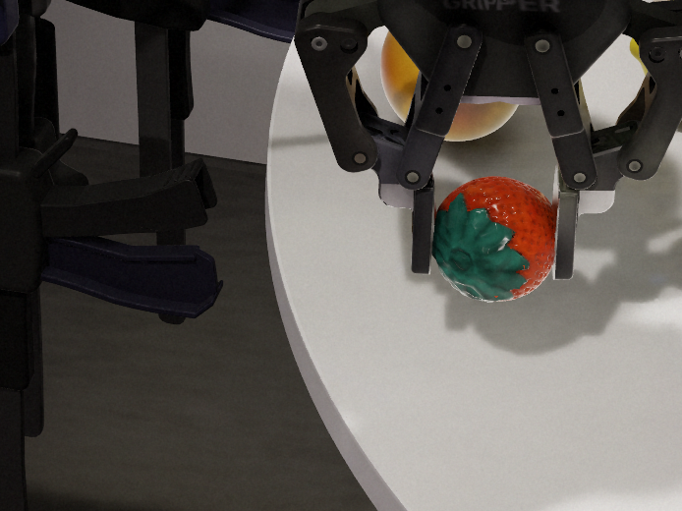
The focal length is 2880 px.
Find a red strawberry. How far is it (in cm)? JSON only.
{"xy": [515, 229], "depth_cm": 99.1}
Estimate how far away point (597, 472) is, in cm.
100.7
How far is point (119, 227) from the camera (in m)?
1.19
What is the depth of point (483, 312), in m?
1.08
